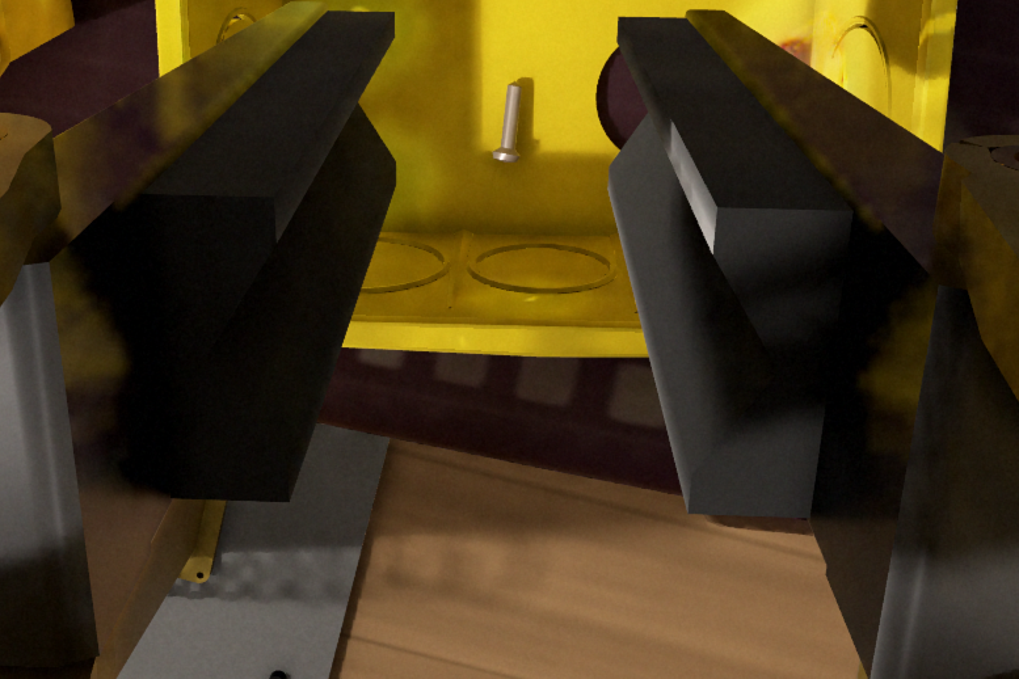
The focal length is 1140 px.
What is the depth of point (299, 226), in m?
0.093
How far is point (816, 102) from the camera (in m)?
0.084
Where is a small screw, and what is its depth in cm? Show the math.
Pixel: (513, 104)
Edge pixels: (506, 162), (508, 85)
Size in the image = sqrt((508 - 506)**2 + (162 - 85)**2) = 77 px
True size ~ 1.3 cm
Depth = focal length * true size / size in the image = 1140 * 1.3 / 77 = 19.2 cm
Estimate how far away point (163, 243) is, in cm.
6.5
